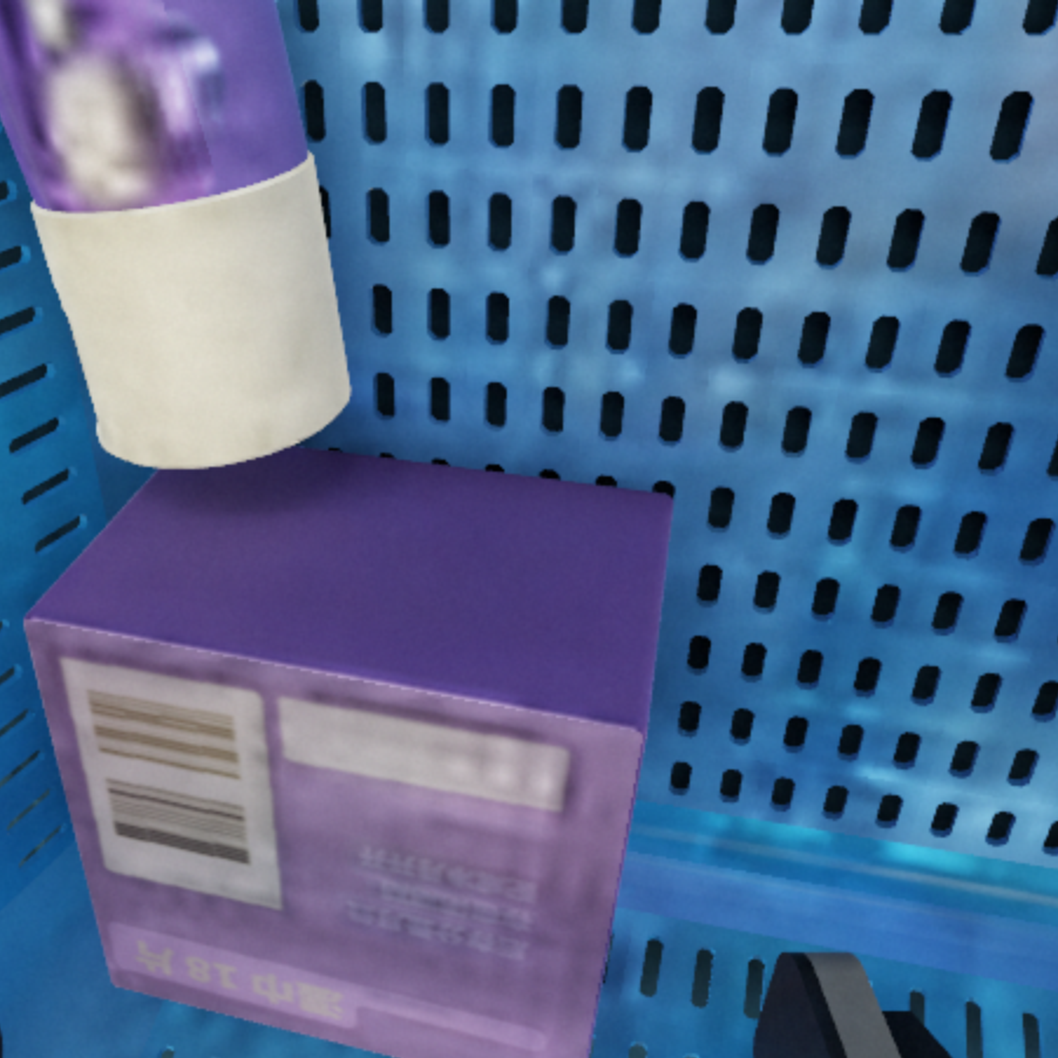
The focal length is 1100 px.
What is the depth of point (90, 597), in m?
0.124
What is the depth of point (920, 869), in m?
0.167
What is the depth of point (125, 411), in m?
0.123
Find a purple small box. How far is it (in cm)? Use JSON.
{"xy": [350, 852], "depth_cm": 12.7}
